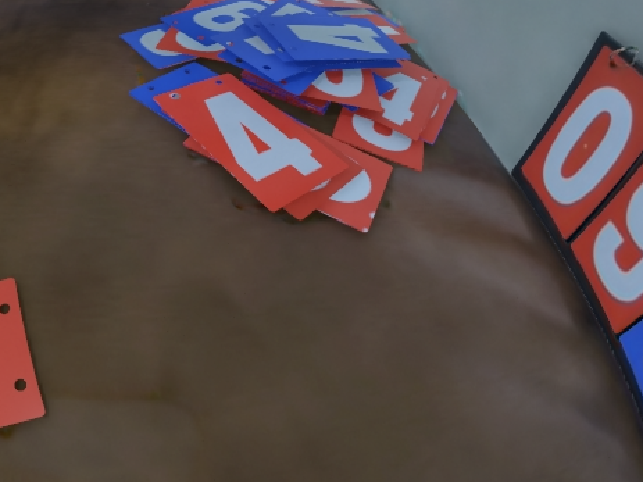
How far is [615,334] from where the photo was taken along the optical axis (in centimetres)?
27.2

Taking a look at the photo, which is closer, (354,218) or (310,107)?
(354,218)

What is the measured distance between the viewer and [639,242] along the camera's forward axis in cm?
24.9

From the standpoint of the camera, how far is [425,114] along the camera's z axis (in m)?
0.38

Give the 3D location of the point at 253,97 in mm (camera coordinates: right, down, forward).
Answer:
(-54, -115, 324)

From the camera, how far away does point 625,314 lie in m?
0.26

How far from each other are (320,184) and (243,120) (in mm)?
80

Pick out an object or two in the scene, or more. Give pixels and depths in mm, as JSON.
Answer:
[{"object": "flip scoreboard", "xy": [613, 207], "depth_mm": 269}, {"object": "blue card", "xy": [329, 31], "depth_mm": 371}]

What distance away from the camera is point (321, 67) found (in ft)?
1.12

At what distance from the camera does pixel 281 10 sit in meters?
0.41

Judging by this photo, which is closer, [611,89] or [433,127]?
[611,89]

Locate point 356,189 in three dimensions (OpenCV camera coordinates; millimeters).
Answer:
(25, -36, 296)

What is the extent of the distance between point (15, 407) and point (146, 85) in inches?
10.39

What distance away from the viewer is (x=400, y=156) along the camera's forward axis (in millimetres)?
340

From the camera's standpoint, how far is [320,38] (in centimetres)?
35.5

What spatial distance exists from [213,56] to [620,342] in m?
0.43

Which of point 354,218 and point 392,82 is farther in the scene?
point 392,82

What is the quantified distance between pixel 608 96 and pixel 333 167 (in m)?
0.23
